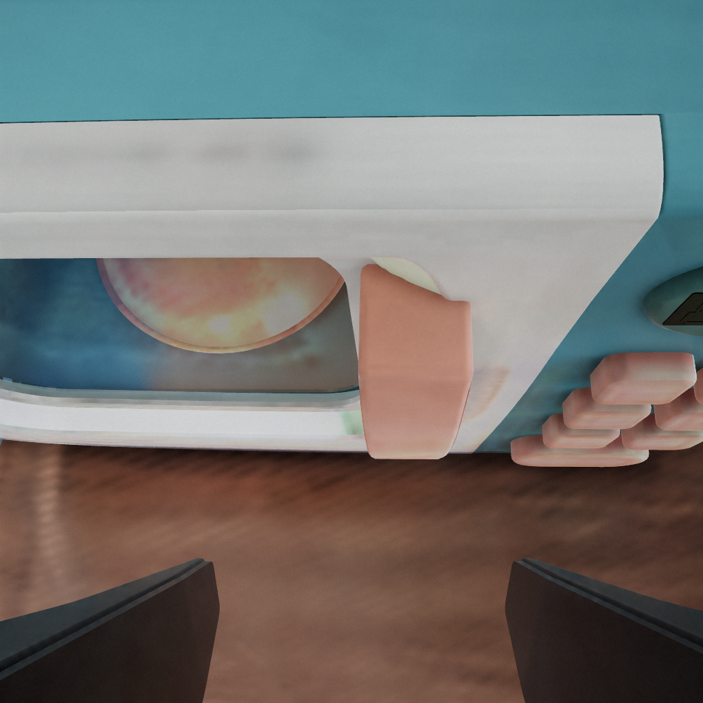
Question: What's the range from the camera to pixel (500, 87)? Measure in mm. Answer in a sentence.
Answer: The camera's distance to pixel (500, 87) comes out to 88 millimeters.

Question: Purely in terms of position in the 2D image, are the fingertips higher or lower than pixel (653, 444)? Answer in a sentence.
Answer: The fingertips are lower in the 2D image.

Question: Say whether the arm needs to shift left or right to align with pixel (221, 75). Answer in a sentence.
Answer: With the gripper as reference, pixel (221, 75) sits to the left.

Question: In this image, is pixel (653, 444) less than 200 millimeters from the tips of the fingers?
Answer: yes

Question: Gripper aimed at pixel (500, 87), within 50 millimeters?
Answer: no

